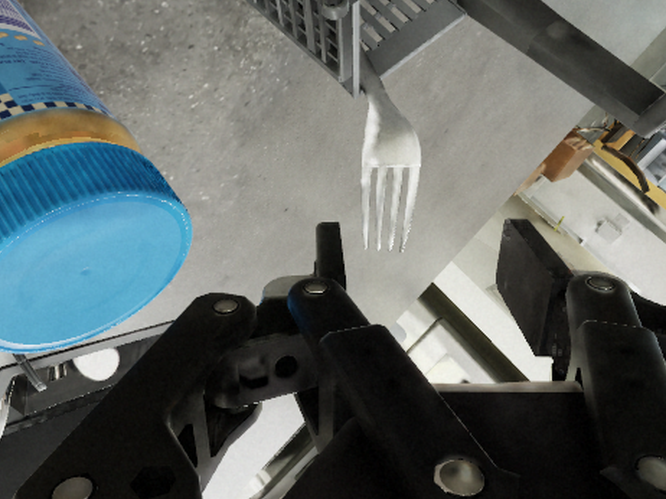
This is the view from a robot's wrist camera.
Quick one: the spot at pixel (549, 140) nearer the lens than the silver fork at (385, 123)?
No

Checking: how far is the spot at pixel (365, 144) from my camera right now (cm)?
Looks like 23.3 cm.

Camera-wise, the spot at pixel (81, 206) or the spot at pixel (201, 84), which is closer?
The spot at pixel (81, 206) is closest.

Going by depth from the camera, is the spot at pixel (277, 130) the nearer one relative to the spot at pixel (338, 157)?
Yes

How far is the silver fork at (385, 123) from the spot at pixel (277, 130) (cm)?
My estimate is 22.4 cm.

What's the range from the camera to the spot at pixel (188, 166) (cm)?
I'd say 40.0 cm.

